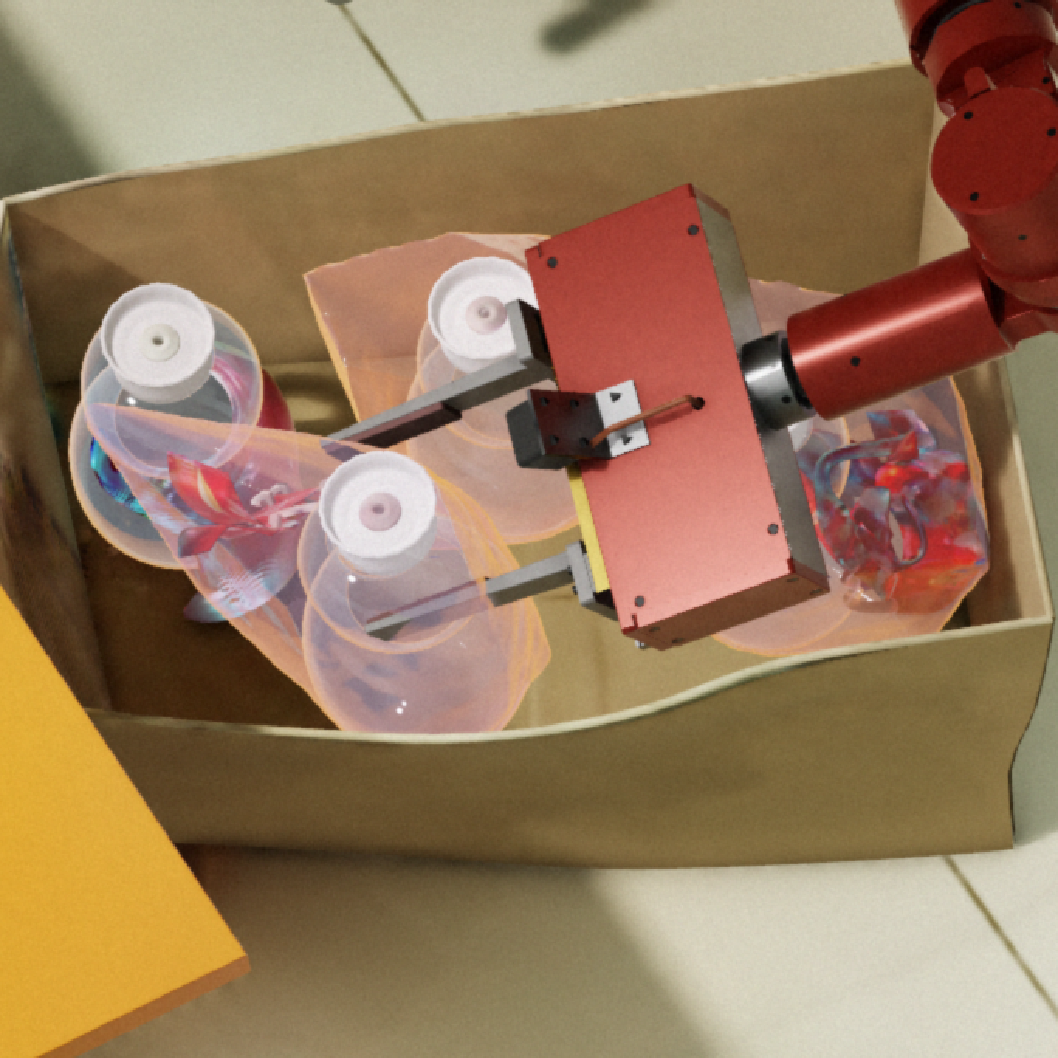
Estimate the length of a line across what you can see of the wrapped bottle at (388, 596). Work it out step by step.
True size ≈ 18.3 cm
Endpoints: (205, 419), (512, 716)
Size in pixels = √((512 − 205)² + (716 − 419)²) = 427 px
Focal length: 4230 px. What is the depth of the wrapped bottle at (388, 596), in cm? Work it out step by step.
Distance = focal length × true size / size in pixels = 4230 × 18.3 / 427 = 181.3 cm
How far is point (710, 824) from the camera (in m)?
1.785
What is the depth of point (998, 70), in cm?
159.3
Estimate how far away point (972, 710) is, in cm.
170.9
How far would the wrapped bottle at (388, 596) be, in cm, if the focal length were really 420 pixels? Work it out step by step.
Distance = focal length × true size / size in pixels = 420 × 18.3 / 427 = 18.0 cm
